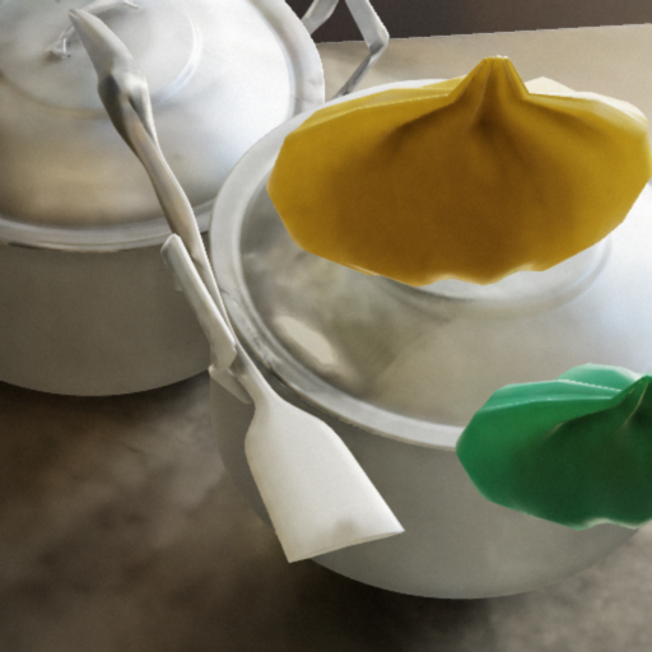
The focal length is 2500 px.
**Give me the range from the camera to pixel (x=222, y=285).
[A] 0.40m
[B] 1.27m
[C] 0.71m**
B

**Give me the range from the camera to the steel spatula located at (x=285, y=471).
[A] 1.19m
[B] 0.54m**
A

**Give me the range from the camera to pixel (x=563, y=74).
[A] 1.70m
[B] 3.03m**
A

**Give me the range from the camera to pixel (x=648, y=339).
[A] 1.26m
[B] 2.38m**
A

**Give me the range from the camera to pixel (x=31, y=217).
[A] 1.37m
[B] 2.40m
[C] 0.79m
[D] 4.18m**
A

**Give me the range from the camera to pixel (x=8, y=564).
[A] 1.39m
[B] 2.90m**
A

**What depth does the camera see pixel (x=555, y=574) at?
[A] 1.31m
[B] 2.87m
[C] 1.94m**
A

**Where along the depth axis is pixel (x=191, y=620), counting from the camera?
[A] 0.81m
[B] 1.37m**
B

